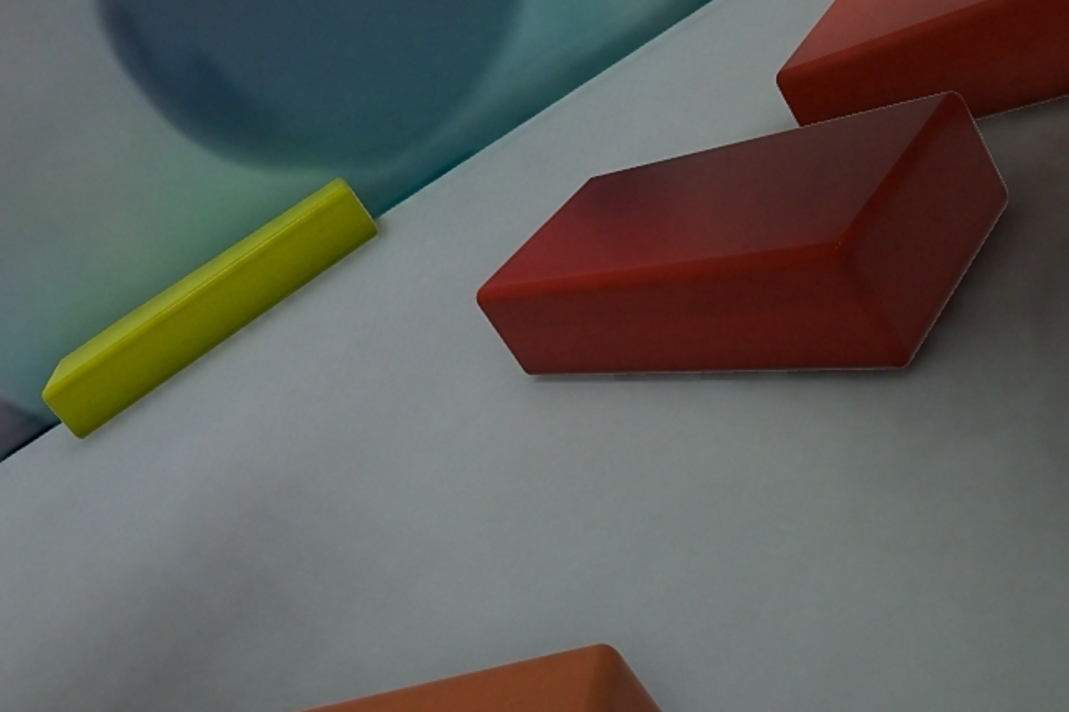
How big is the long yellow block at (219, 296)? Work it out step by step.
True size: about 9.1 cm
Edges: (54, 411), (359, 200)
Apparent size = sqrt((359 - 54)^2 + (411 - 200)^2) = 371 px
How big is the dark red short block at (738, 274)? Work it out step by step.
True size: about 6.4 cm
Edges: (497, 332), (1003, 211)
Apparent size = sqrt((1003 - 497)^2 + (332 - 211)^2) = 520 px
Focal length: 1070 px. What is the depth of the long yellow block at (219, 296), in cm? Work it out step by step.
Distance from the camera = focal length * true size / apparent size = 1070 * 9.1 / 371 = 26.2 cm
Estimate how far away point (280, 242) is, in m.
0.270
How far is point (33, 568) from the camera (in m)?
0.205
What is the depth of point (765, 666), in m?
0.083
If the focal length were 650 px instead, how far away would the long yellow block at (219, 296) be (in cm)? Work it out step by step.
Distance from the camera = focal length * true size / apparent size = 650 * 9.1 / 371 = 15.9 cm
